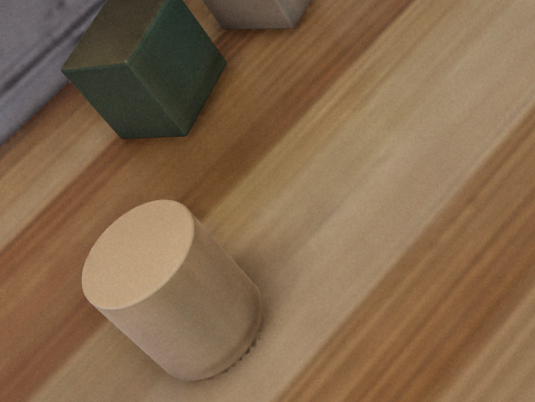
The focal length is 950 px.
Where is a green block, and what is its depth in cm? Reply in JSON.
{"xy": [131, 55], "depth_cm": 25.5}
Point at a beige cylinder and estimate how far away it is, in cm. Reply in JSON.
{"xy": [175, 275], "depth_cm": 19.0}
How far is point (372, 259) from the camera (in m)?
0.210
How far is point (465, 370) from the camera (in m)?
0.181
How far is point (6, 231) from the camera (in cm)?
28.4
